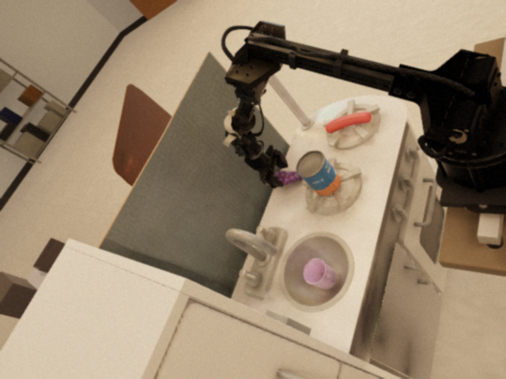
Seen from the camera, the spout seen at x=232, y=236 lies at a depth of 23.8 inches.
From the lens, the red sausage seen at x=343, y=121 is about 29.7 inches away.
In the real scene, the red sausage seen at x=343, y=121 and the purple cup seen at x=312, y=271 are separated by 13.5 inches, point to point.
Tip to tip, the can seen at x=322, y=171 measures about 4.0 inches.
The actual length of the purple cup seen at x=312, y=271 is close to 2.7 inches.
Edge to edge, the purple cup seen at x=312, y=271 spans 1.9 inches.
